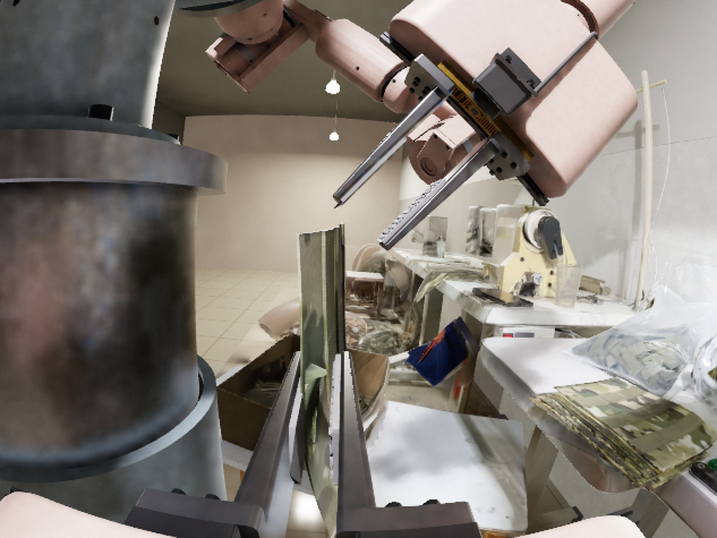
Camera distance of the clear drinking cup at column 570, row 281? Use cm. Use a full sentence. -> The clear drinking cup at column 570, row 281 appears at a camera distance of 74.3 cm.
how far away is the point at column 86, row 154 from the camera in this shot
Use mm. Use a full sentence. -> The distance from the camera to the point at column 86, row 154 is 83 mm.
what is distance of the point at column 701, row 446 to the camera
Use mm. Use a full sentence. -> The point at column 701, row 446 has a depth from the camera of 238 mm.
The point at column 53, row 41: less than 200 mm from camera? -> Yes
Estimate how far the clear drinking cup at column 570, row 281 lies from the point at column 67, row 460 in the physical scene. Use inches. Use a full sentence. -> The Euclidean distance from the point at column 67, row 460 to the clear drinking cup at column 570, row 281 measures 34.5 in.
